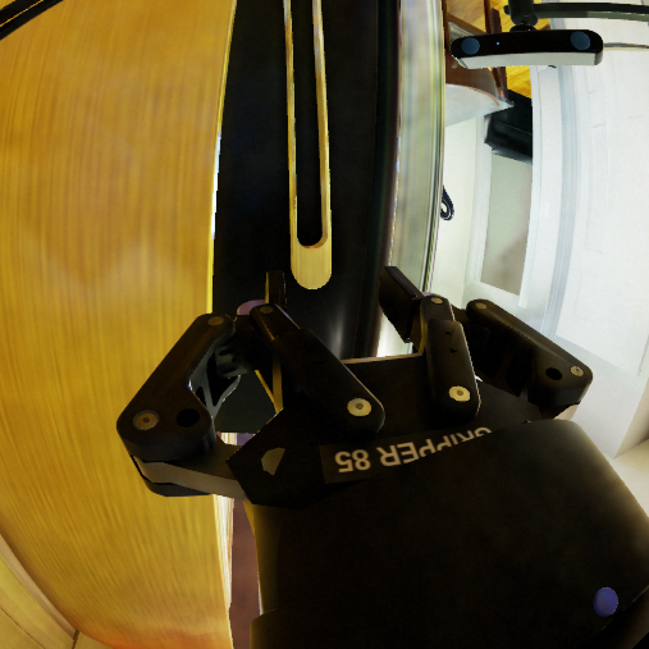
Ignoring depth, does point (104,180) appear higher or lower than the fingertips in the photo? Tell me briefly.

In the photo, point (104,180) appears higher than the fingertips.

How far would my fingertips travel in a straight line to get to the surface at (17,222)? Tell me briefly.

The surface at (17,222) sits 0.222 m from the gripper's fingertips.

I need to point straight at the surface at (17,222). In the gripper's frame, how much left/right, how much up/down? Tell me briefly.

The gripper should go 0.214 m left and 0.030 m up.

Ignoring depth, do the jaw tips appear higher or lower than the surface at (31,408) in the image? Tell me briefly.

In the image, the jaw tips appear higher than the surface at (31,408).

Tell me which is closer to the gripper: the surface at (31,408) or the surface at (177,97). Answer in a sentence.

Weighing the surface at (31,408) against the surface at (177,97), the one closer to the hand is the surface at (177,97).

